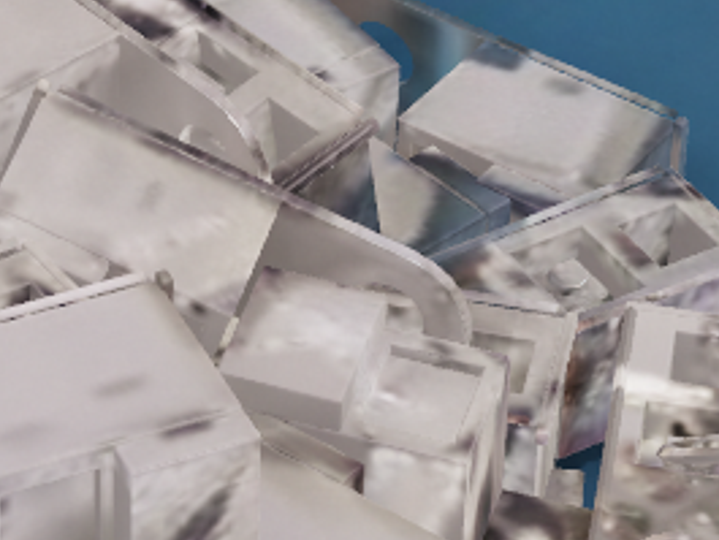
Is it the spot at pixel x=261, y=6 or the spot at pixel x=23, y=307 that's closer to the camera? the spot at pixel x=23, y=307
How far is the spot at pixel x=139, y=210 to the spot at pixel x=242, y=253 in m? 0.010 metres
In this picture, how far from the camera is the spot at pixel x=242, y=253 in m? 0.525 metres
Tell me the distance from the camera to the spot at pixel x=237, y=500. [m] 0.478 metres
In this photo, does the spot at pixel x=90, y=199 lie less than 1 metre from the point the shot was taken from? Answer yes or no. yes
